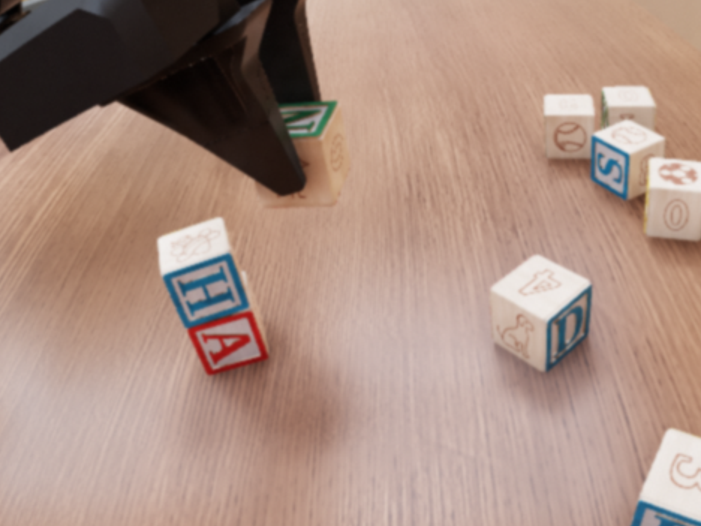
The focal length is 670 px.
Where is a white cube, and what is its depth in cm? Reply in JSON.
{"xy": [551, 309], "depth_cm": 24.3}
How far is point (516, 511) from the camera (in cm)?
21.4
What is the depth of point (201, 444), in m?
0.26
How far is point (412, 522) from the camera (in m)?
0.22
